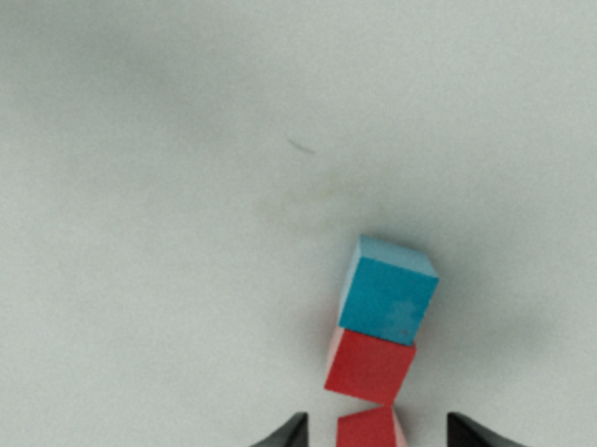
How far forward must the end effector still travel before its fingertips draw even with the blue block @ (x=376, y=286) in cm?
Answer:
0.7 cm.
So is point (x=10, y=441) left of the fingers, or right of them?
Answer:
Left.
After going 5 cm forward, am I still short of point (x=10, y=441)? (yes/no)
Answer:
Yes.
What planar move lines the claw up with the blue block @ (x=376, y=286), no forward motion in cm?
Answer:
Left by 0.0 cm, up by 7.0 cm.
